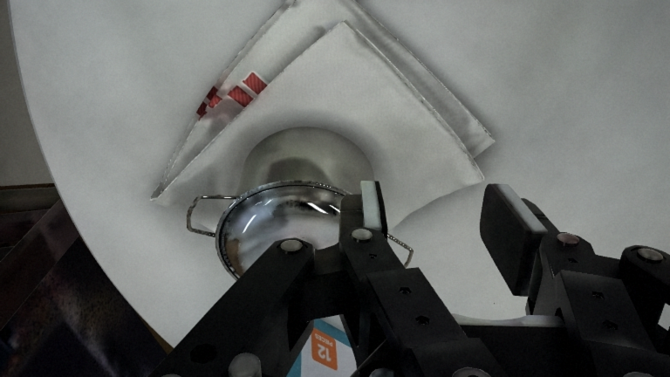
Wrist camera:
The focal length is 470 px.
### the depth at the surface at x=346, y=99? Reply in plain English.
The range from the camera to the surface at x=346, y=99 is 27.8 centimeters.

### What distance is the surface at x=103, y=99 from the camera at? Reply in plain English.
Looking through the camera, the surface at x=103, y=99 is about 29.8 centimeters away.

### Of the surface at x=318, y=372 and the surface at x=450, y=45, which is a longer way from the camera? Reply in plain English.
Of the surface at x=318, y=372 and the surface at x=450, y=45, the more remote from the camera is the surface at x=318, y=372.

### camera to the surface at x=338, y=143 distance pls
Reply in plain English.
The surface at x=338, y=143 lies at roughly 28.2 centimeters from the camera.

